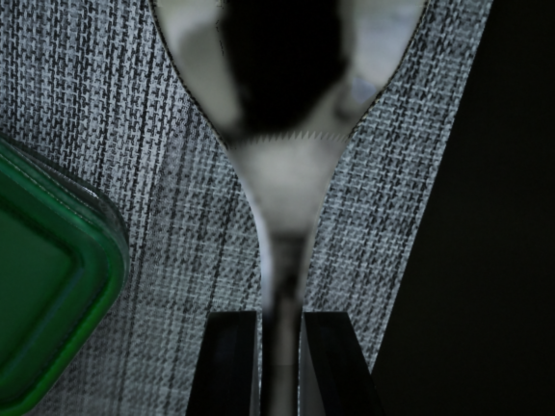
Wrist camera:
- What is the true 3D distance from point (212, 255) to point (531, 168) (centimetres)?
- 11.3 cm
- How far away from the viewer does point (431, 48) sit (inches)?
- 7.0 in
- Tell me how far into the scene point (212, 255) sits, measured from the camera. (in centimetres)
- 20.0 cm
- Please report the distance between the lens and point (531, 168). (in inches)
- 7.6 in
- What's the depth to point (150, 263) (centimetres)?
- 20.1 cm
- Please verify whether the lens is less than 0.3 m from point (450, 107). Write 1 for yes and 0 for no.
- 1
